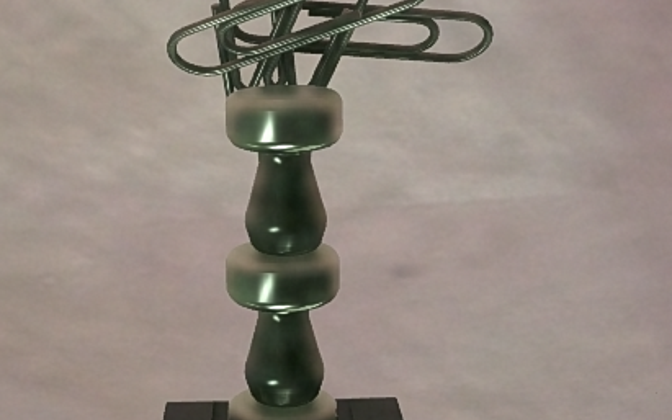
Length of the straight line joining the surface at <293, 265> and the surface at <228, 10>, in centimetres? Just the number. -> 2.6
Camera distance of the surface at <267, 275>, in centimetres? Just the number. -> 14.5
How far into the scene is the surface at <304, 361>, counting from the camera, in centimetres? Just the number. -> 15.0
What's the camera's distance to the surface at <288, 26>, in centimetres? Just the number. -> 14.8
